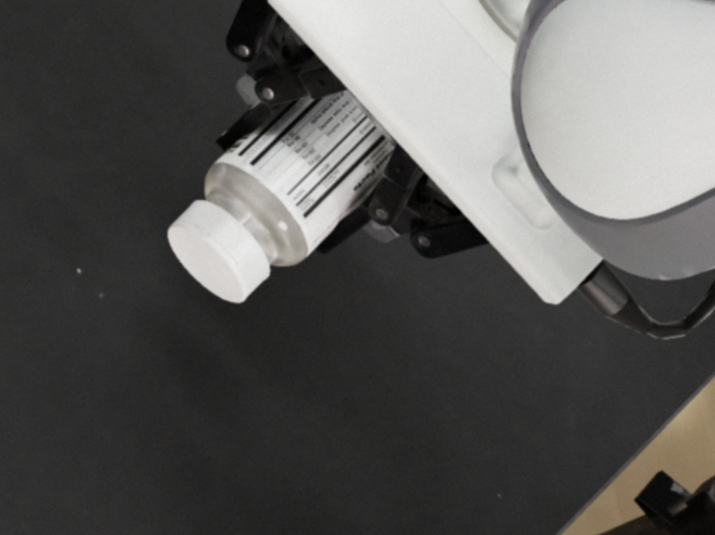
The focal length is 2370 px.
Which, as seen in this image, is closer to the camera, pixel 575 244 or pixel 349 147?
pixel 575 244

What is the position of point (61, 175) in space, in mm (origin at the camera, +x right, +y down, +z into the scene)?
(-119, -37, 955)

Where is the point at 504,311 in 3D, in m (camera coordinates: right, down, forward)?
(0.065, 0.019, 1.049)

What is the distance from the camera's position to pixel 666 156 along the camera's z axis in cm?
61.1

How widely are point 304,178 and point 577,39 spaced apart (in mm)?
280

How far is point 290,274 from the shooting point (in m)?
0.996

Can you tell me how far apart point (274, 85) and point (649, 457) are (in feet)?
4.017

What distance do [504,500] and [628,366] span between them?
0.342 ft

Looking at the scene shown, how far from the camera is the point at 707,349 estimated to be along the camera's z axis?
110.4cm

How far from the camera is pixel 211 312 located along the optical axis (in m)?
0.968

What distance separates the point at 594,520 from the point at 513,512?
99.7cm

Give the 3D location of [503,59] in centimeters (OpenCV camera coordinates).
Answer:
(4.7, -6.7, 76.0)

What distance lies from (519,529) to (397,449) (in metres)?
0.065

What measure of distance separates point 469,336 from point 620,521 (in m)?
1.005

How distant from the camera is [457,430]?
1.010 meters

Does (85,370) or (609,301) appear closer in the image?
(609,301)

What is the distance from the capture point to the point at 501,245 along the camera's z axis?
74.3cm

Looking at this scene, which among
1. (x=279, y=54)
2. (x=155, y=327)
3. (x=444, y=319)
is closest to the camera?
(x=279, y=54)

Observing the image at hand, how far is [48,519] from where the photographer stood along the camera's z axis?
89.4cm

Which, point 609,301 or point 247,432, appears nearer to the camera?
point 609,301

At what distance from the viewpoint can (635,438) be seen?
1060 millimetres

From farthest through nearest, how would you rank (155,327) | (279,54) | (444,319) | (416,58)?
(444,319), (155,327), (279,54), (416,58)

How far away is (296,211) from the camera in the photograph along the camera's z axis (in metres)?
0.889
